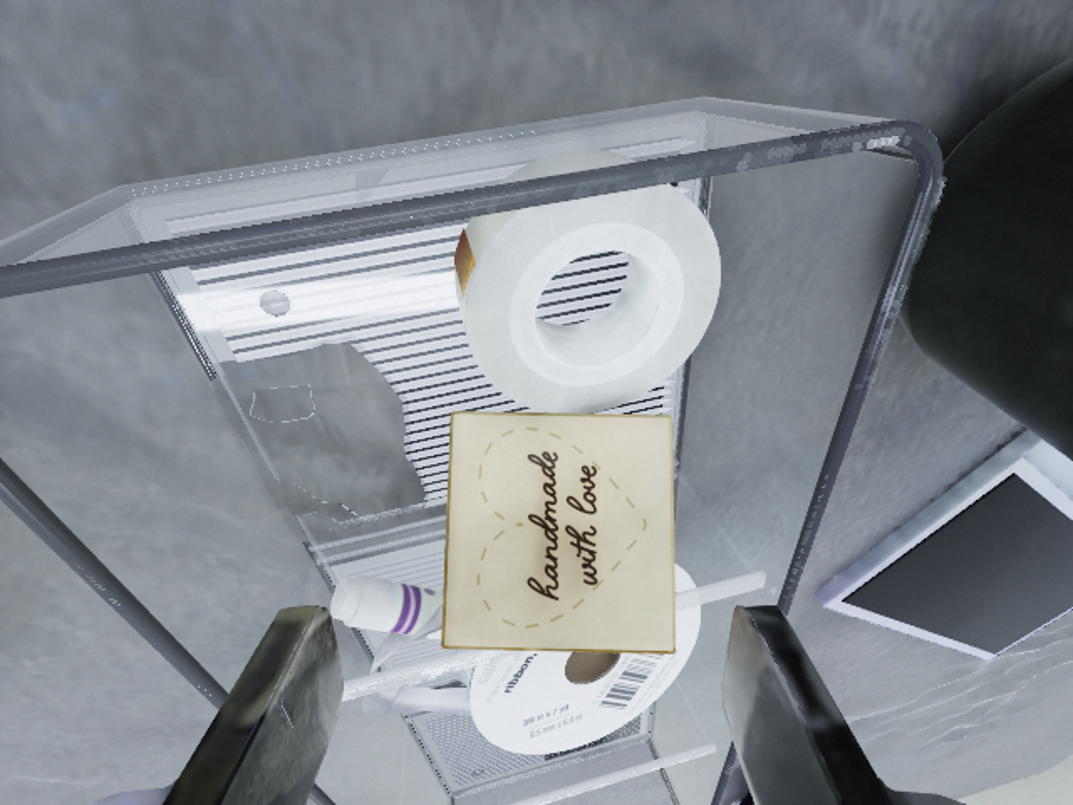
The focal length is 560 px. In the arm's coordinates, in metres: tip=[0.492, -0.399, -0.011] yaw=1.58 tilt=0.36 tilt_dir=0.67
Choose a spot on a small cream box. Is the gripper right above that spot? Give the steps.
Small cream box: pixel (565, 569)
Where the gripper would land: (498, 485)
Offset right in the image: about 0.012 m
Offset up in the image: about -0.012 m
Image right, in the arm's axes = (cos(yaw), sin(yaw)) = (cos(1.58), sin(1.58)) = (-0.009, 1.000)
Image up, in the arm's axes = (-sin(yaw), cos(yaw)) = (-1.000, -0.009)
Move = offset right * image right + offset up * image up = 0.012 * (-0.009, 1.000) + (-0.012) * (-1.000, -0.009) = (0.012, 0.012) m
New position = tip + move = (0.492, -0.399) + (0.012, 0.012) = (0.504, -0.387) m
Distance to move = sqrt(0.012^2 + 0.012^2) = 0.017 m
Lined up (within 0.02 m)? 0.017 < 0.02, so yes
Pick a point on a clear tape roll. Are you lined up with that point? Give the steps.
Clear tape roll: pixel (664, 312)
Where the gripper would land: (498, 485)
Offset right in the image: about 0.038 m
Offset up in the image: about 0.035 m
Image right, in the arm's axes = (cos(yaw), sin(yaw)) = (cos(1.58), sin(1.58)) = (-0.009, 1.000)
Image up, in the arm's axes = (-sin(yaw), cos(yaw)) = (-1.000, -0.009)
Move = offset right * image right + offset up * image up = 0.038 * (-0.009, 1.000) + 0.035 * (-1.000, -0.009) = (-0.035, 0.038) m
New position = tip + move = (0.492, -0.399) + (-0.035, 0.038) = (0.457, -0.361) m
Distance to move = sqrt((-0.035)^2 + 0.038^2) = 0.052 m
Lined up (within 0.02 m)? 0.052 >= 0.02, so no
